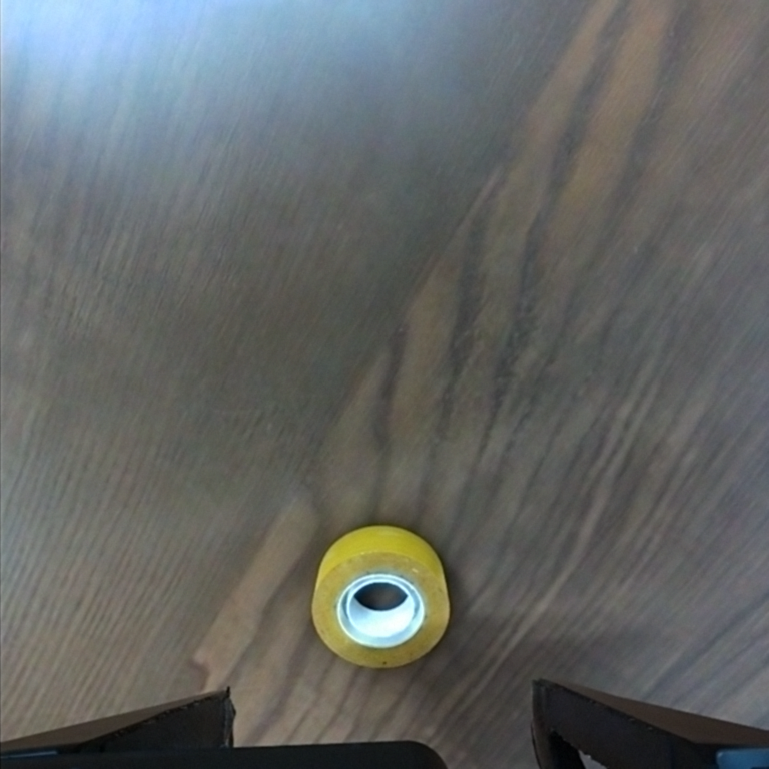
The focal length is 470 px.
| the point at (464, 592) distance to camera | 21.0 cm |
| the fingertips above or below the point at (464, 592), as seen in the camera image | Below |
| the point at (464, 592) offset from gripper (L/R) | Right 3.6 cm |
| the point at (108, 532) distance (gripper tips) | 14.1 cm |
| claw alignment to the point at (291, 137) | Left 3.2 cm / up 18.1 cm |
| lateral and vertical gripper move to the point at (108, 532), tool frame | Left 11.8 cm / up 3.6 cm |
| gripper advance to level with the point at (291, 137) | 1.5 cm |
